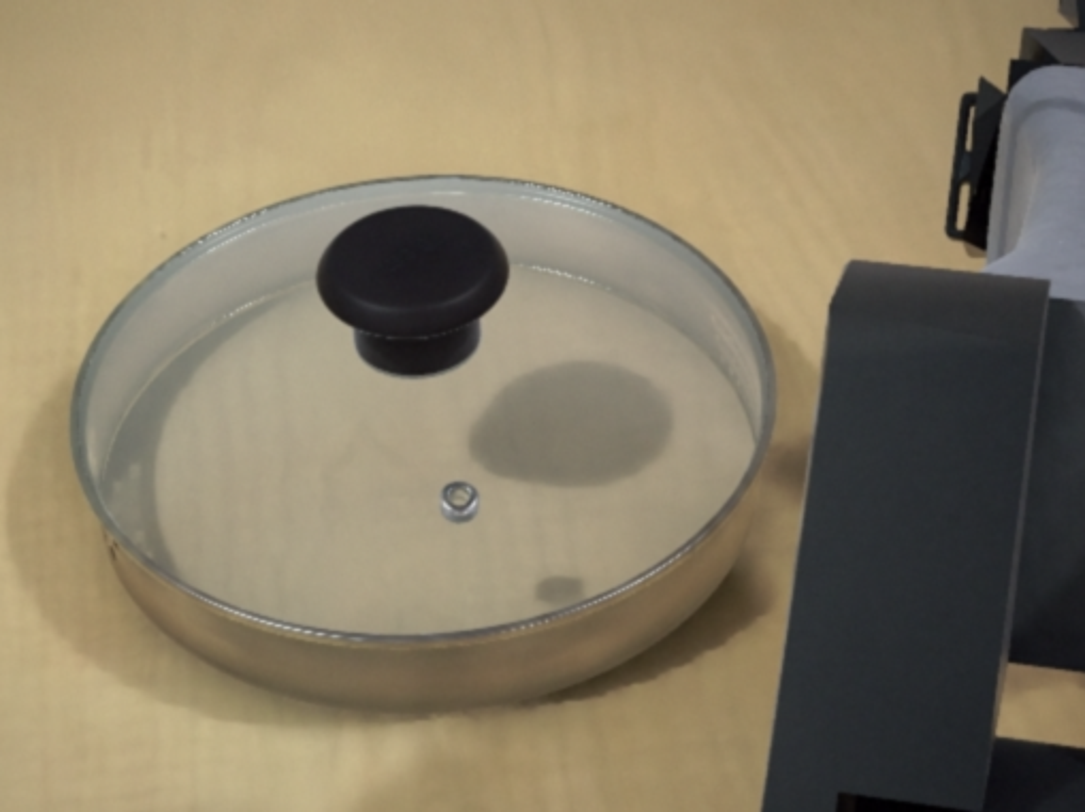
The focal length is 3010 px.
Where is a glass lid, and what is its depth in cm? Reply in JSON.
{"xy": [218, 403], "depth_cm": 85.5}
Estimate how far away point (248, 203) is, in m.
1.003
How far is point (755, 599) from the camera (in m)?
0.850
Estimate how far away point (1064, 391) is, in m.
0.429
